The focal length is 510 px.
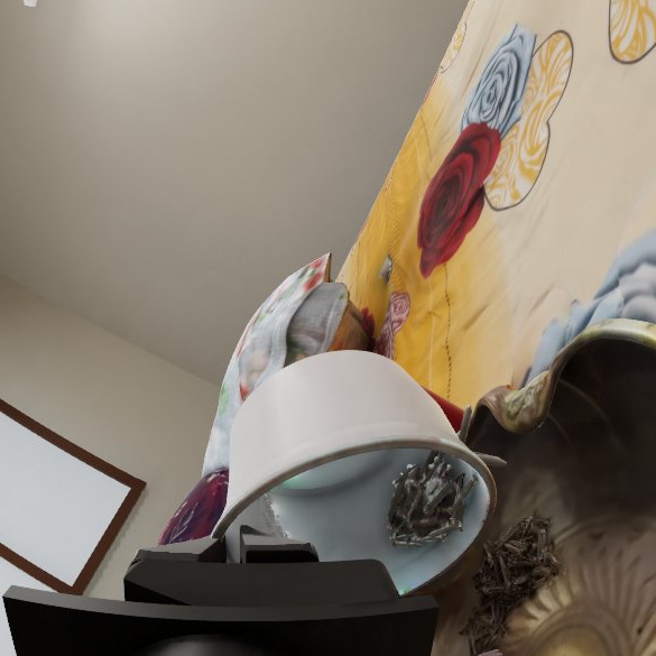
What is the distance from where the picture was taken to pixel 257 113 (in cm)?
171.0

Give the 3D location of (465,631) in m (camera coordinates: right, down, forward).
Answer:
(0.091, 0.189, 0.273)

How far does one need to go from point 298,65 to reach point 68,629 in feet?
5.77

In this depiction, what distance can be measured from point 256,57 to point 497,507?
5.521 feet

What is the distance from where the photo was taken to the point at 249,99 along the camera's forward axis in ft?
5.51

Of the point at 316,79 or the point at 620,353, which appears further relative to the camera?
the point at 316,79

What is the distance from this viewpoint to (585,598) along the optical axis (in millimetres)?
201

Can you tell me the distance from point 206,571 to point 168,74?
192.5cm

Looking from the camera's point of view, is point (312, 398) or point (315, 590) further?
point (312, 398)

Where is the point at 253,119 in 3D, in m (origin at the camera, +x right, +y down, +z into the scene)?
(-0.257, -0.757, 1.726)

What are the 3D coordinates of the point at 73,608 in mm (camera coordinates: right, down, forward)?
(-55, 66, 94)

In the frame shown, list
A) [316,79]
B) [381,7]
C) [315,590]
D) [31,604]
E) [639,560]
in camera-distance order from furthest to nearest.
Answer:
[316,79] > [381,7] > [639,560] > [315,590] > [31,604]

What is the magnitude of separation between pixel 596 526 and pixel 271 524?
0.17 m

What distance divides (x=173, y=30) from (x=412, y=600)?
6.288 ft

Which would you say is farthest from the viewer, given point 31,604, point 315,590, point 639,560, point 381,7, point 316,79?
point 316,79

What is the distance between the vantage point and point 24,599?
0.302 ft

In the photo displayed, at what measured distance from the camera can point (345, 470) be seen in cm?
27.2

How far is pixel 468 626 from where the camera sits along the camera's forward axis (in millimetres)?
272

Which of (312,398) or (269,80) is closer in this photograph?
(312,398)

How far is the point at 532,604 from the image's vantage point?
0.770ft

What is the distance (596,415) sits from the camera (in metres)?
0.23

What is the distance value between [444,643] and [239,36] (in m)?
1.77

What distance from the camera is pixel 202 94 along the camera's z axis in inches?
66.83
